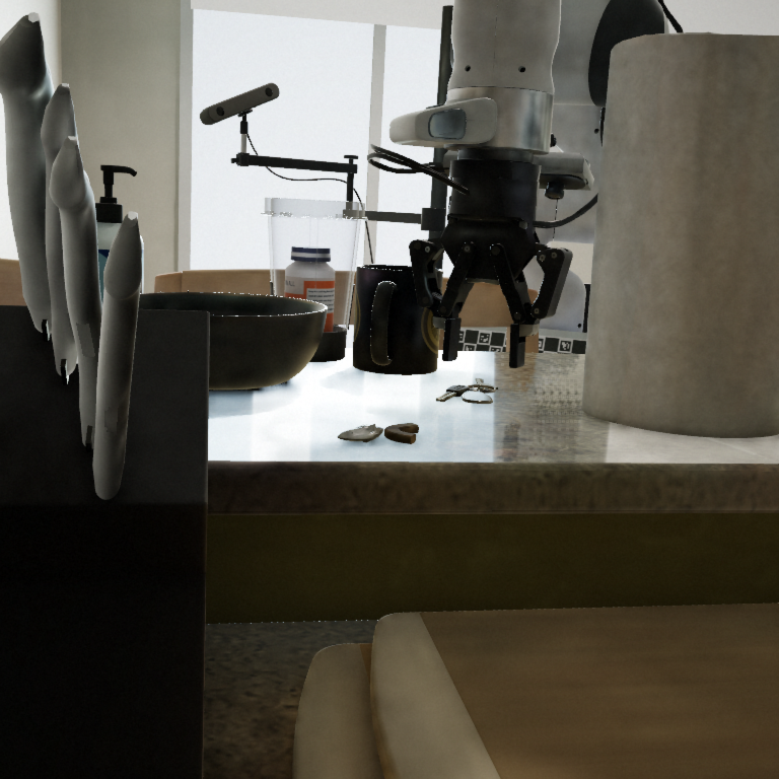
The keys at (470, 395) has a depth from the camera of thirty-two inches.
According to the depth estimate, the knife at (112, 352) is twelve inches from the camera.
